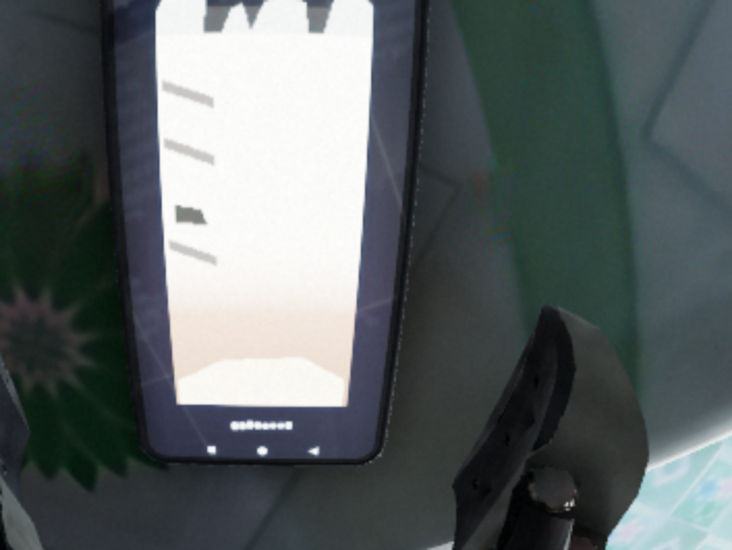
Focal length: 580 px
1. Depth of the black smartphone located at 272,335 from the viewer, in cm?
15.4
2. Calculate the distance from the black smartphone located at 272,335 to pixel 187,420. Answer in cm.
3.8
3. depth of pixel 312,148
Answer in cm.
13.7
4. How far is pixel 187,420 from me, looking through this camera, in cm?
16.1
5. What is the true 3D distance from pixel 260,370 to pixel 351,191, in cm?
5.5
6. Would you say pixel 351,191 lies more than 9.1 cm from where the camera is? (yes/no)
yes
